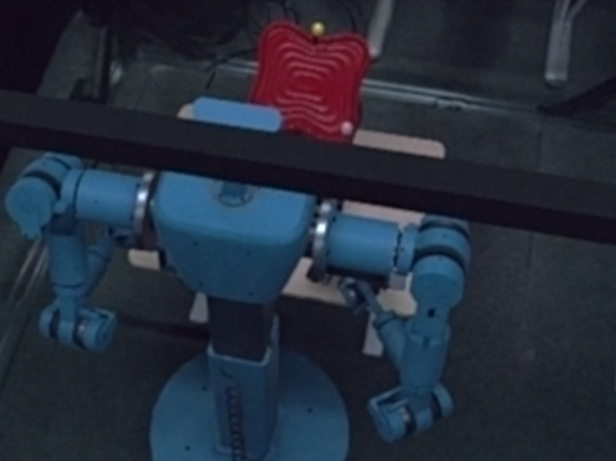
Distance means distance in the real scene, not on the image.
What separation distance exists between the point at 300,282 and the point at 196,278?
74.8 cm

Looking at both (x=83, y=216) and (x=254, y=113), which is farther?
(x=83, y=216)

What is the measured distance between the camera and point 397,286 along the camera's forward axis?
7.491ft

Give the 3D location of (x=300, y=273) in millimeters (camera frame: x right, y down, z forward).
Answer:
(-19, 116, 2574)

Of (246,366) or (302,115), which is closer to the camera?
(246,366)

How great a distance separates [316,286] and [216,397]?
41.8cm

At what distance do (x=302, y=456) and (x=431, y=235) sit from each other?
1081mm

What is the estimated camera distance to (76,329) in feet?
6.739

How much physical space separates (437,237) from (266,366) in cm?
60.7

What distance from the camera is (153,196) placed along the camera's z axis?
1800 millimetres

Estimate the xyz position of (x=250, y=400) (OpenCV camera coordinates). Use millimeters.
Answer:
(-140, 417, 2322)

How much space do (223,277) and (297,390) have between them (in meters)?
1.004

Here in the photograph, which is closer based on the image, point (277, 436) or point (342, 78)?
point (342, 78)

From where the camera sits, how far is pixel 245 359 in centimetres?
216.2

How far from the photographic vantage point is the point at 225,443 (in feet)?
8.508

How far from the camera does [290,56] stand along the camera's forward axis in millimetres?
2476

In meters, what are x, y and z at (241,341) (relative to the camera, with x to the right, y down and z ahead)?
(-0.146, 0.245, 2.093)

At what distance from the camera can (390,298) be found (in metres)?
2.537

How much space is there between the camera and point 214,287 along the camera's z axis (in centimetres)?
185.1

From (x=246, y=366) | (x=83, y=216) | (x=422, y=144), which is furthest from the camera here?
(x=422, y=144)

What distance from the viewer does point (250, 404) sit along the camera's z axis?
234.0cm

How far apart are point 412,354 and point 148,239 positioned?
550 mm

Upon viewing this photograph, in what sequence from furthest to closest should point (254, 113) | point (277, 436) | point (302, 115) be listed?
1. point (277, 436)
2. point (302, 115)
3. point (254, 113)
